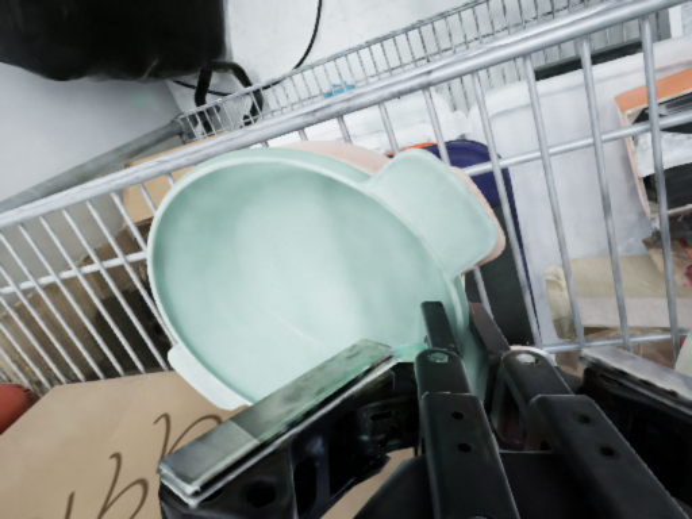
Input: Pixel <558, 438> further away than pixel <535, 329>? Reply YES or NO.
Output: NO.
Input: Pixel <356, 389> further away than pixel <580, 515>? Reply YES or NO.
Output: YES.
Input: Pixel <180, 253> further away than pixel <673, 337>? Reply YES or NO.
Output: NO.
Input: please estimate depth for pixel <343, 395>
Use centimeters. Digits only.
Output: 10.5
